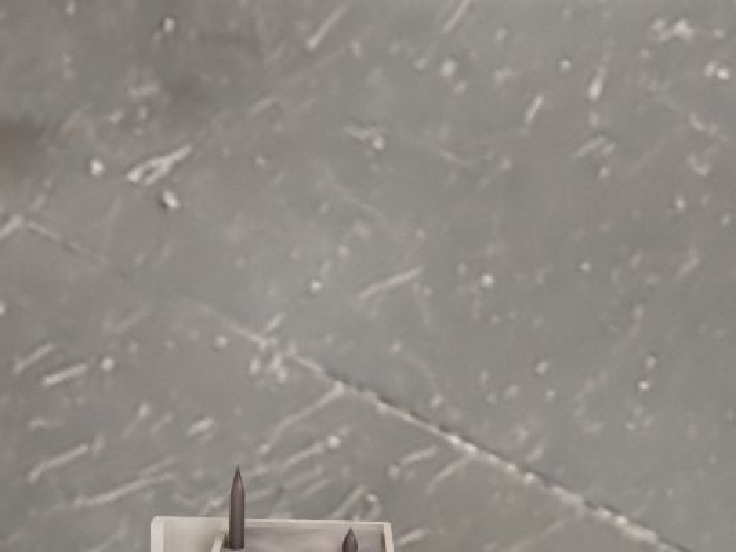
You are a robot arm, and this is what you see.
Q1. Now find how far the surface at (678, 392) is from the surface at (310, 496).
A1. 9.6 cm

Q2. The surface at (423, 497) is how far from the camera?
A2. 23.1 cm

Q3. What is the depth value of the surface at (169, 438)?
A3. 22.7 cm

